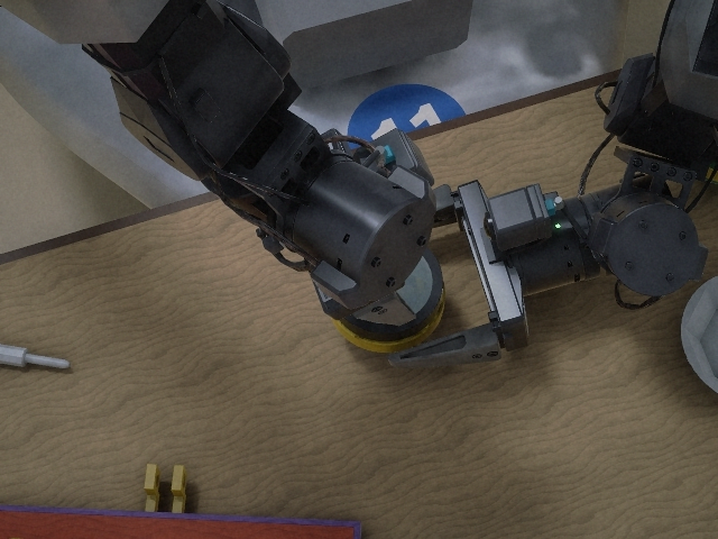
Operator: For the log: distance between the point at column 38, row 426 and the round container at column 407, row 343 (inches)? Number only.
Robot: 10.1
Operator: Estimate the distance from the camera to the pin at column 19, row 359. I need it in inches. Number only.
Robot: 37.2
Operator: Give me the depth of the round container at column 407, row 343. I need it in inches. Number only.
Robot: 36.0
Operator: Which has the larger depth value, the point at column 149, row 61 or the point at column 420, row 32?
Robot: point at column 420, row 32
